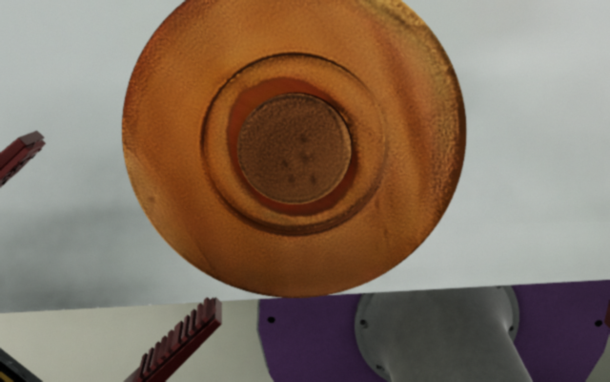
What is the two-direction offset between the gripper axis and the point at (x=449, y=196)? 1.5 inches right and 0.5 inches down.
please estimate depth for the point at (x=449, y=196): Approximately 5.3 inches.
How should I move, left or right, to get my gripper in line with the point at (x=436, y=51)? Right.
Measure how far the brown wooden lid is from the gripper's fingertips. Approximately 2.2 inches.
